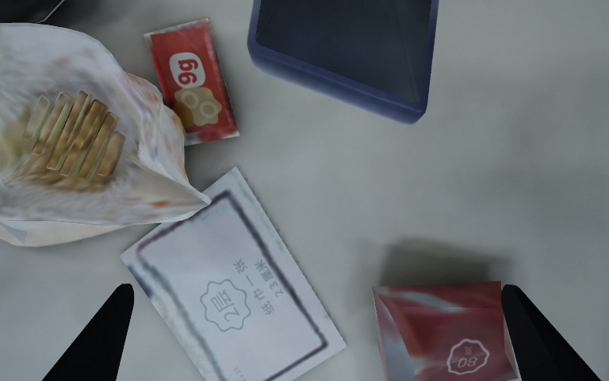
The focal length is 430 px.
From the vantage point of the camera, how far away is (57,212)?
26.8cm

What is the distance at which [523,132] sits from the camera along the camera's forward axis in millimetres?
331

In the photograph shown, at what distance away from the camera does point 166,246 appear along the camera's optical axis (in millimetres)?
347

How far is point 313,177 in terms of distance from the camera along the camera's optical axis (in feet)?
1.110

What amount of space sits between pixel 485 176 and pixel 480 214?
0.101ft

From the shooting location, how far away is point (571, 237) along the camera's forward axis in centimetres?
34.9

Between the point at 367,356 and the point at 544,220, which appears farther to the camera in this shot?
the point at 367,356

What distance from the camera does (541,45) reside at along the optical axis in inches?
12.46

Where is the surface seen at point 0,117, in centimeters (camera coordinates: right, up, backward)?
(-21.0, 5.1, -30.0)

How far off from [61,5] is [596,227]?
44.0 cm

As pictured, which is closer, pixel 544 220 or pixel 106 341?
pixel 106 341

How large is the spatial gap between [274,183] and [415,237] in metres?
0.121

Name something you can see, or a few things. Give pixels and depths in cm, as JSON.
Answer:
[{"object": "fry", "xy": [55, 116], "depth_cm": 29.2}, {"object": "red packet", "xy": [175, 68], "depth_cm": 31.0}]

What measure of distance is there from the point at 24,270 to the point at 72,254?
43 mm

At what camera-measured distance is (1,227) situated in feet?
0.941

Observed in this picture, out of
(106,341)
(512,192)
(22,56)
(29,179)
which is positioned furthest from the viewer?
(512,192)

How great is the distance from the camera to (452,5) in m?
0.310

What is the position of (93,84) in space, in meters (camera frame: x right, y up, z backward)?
(-0.145, 0.073, -0.300)
